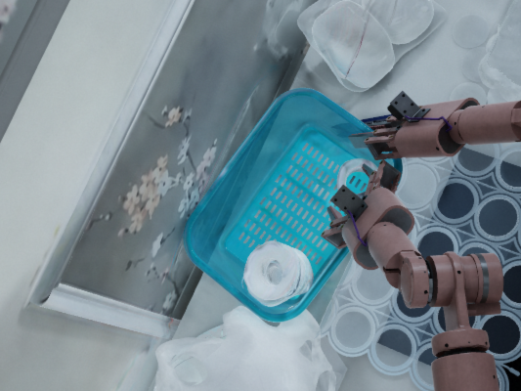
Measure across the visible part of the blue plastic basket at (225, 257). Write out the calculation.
True span ≈ 30.0 cm
Edges: (226, 290), (355, 117)
Span in the image = sqrt((355 - 226)^2 + (290 - 117)^2) = 216 px
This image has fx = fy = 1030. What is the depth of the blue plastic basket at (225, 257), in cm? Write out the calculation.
Distance from the camera = focal length * true span / span in the image = 1030 * 30.0 / 216 = 143.1 cm
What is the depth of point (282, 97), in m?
1.46
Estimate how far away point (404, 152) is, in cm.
131.8
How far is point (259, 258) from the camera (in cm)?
139.6
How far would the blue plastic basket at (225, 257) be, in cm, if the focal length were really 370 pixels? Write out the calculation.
Distance from the camera = focal length * true span / span in the image = 370 * 30.0 / 216 = 51.4 cm
